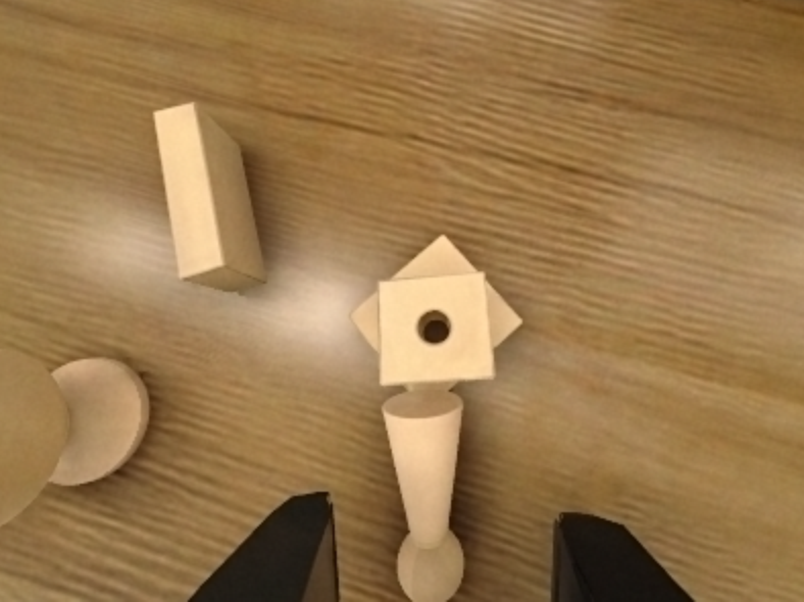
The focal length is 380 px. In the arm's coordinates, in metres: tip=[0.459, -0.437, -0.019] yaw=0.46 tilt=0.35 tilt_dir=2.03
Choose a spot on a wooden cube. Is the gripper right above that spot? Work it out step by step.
Wooden cube: pixel (405, 333)
Going straight down, the gripper lands at: (445, 482)
Offset right in the image ≈ -0.010 m
Offset up in the image ≈ 0.042 m
Image right, in the arm's axes = (cos(yaw), sin(yaw)) = (cos(0.46), sin(0.46)) = (0.896, 0.444)
Image up, in the arm's axes = (-sin(yaw), cos(yaw)) = (-0.444, 0.896)
Move = offset right × image right + offset up × image up = -0.010 × (0.896, 0.444) + 0.042 × (-0.444, 0.896) = (-0.028, 0.033) m
Goal = tip + move = (0.459, -0.437) + (-0.028, 0.033) = (0.431, -0.404) m
Distance to move = √((-0.028)² + 0.033²) = 0.043 m
Lined up (within 0.02 m)? 0.043 ≥ 0.02, so no
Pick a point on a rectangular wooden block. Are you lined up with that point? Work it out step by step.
Rectangular wooden block: pixel (190, 133)
Going straight down, the gripper lands at: (445, 482)
Offset right in the image ≈ -0.084 m
Offset up in the image ≈ 0.107 m
Image right, in the arm's axes = (cos(yaw), sin(yaw)) = (cos(0.46), sin(0.46)) = (0.896, 0.444)
Image up, in the arm's axes = (-sin(yaw), cos(yaw)) = (-0.444, 0.896)
Move = offset right × image right + offset up × image up = -0.084 × (0.896, 0.444) + 0.107 × (-0.444, 0.896) = (-0.123, 0.059) m
Goal = tip + move = (0.459, -0.437) + (-0.123, 0.059) = (0.336, -0.378) m
Distance to move = √((-0.123)² + 0.059²) = 0.136 m
Lined up (within 0.02 m)? 0.136 ≥ 0.02, so no
